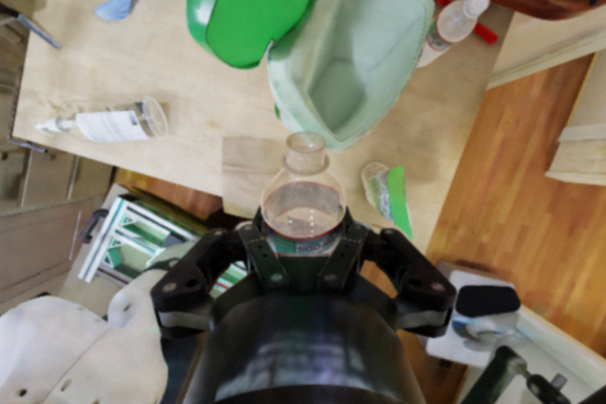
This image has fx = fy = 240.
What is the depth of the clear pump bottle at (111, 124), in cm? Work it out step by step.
Physical size ≈ 9.5 cm
Endpoints: (110, 99), (112, 142)
Apparent size = √((112 - 110)² + (142 - 99)²) = 43 px
Depth = focal length · physical size / apparent size = 240 · 9.5 / 43 = 53.0 cm
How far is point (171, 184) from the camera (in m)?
1.474
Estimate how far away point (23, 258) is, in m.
1.099
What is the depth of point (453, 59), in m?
0.568
